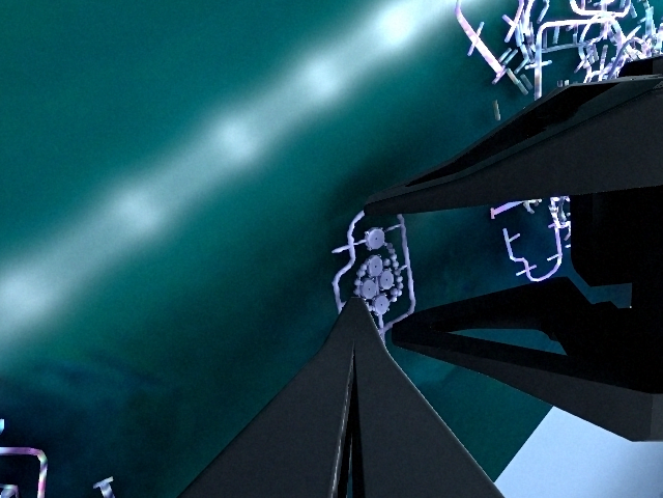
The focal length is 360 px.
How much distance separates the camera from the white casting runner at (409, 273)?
0.143 m.
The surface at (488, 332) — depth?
0.205 m.
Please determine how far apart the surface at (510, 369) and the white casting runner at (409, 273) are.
0.048 m.
